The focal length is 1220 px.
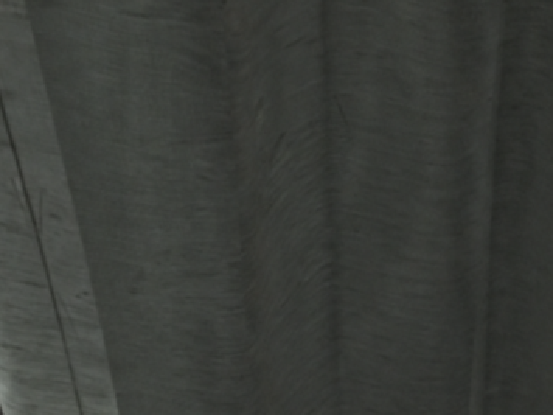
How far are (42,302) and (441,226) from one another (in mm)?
419

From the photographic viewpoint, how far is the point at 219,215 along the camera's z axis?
2.272 ft

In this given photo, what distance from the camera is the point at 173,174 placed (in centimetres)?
67.1

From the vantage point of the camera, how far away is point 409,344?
40.56 inches

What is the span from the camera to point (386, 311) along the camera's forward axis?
1009 millimetres

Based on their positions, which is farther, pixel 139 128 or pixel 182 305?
pixel 182 305

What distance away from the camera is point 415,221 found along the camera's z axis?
0.923m

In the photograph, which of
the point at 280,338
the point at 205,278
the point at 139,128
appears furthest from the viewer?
the point at 280,338

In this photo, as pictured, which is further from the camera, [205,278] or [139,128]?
[205,278]

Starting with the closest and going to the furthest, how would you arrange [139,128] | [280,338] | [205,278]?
[139,128]
[205,278]
[280,338]

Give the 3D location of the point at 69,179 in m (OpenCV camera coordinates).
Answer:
(-0.117, -0.016, 0.697)

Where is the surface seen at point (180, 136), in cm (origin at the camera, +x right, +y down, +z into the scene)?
(-5.1, -3.8, 64.9)

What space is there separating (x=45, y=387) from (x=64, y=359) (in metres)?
0.030

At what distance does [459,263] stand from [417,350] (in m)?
0.117

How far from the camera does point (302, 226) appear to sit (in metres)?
0.940

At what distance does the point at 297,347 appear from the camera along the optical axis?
40.40 inches

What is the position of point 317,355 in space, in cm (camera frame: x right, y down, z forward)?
(3.6, 12.9, 106.1)

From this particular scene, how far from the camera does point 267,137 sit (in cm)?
84.6

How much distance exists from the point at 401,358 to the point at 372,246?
0.441 ft

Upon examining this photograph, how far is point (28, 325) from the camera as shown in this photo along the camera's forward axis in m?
0.588

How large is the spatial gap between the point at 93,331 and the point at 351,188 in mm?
387

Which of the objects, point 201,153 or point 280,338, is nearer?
point 201,153

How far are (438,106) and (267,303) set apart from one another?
0.695 feet
